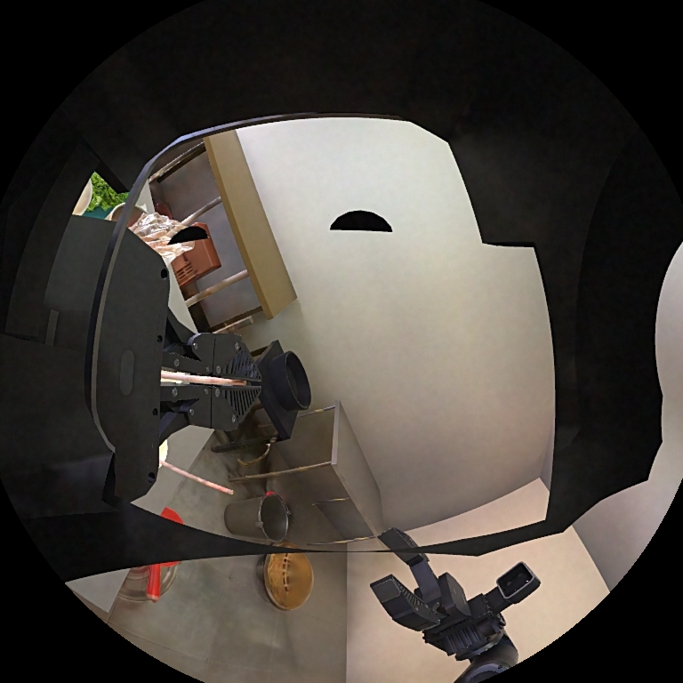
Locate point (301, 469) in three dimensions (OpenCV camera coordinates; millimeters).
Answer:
(-237, 764, 1374)

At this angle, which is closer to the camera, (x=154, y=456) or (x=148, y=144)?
(x=148, y=144)

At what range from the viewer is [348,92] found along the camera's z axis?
0.81 inches

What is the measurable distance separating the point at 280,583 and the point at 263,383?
1.350 metres

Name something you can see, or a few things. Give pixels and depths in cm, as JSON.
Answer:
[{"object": "dark grey pail", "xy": [242, 517], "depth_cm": 115.2}, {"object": "golden-brown dome", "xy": [299, 575], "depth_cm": 117.8}]

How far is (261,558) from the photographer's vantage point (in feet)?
3.953

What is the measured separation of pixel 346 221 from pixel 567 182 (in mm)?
19

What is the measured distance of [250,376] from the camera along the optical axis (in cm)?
17.9

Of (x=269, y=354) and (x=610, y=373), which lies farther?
(x=269, y=354)

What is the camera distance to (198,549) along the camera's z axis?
1.0cm

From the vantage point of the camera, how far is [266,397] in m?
1.241

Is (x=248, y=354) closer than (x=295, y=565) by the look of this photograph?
Yes

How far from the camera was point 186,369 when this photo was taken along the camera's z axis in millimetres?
103

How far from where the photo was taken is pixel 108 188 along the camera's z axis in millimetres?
278

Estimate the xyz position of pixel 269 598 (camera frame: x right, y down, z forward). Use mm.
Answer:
(-459, 1644, 977)

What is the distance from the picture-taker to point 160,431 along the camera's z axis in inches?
3.40

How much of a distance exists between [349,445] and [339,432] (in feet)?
0.828
